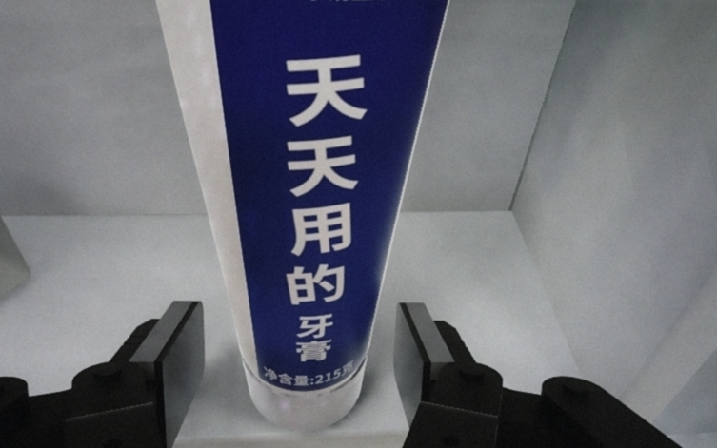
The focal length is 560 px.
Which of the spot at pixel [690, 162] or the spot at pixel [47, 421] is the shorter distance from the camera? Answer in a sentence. Looking at the spot at pixel [690, 162] and the spot at pixel [47, 421], what sits nearer the lens is the spot at pixel [47, 421].
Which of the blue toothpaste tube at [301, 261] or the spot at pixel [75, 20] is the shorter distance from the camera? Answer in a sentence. Looking at the blue toothpaste tube at [301, 261] and the spot at pixel [75, 20], what sits nearer the lens is the blue toothpaste tube at [301, 261].
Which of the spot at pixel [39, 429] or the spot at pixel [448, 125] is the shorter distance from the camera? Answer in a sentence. Looking at the spot at pixel [39, 429] and the spot at pixel [448, 125], what sits nearer the lens is the spot at pixel [39, 429].
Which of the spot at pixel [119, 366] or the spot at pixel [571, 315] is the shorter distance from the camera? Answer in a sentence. Looking at the spot at pixel [119, 366] and the spot at pixel [571, 315], what sits nearer the lens is the spot at pixel [119, 366].
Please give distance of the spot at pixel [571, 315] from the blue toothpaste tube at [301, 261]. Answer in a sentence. Taking depth into account, the spot at pixel [571, 315] and the blue toothpaste tube at [301, 261] are 10.9 centimetres apart.
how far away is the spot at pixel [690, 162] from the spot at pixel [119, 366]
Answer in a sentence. Measured in 3D, the distance from the spot at pixel [119, 366] to the spot at pixel [690, 162] is 12.6 centimetres.
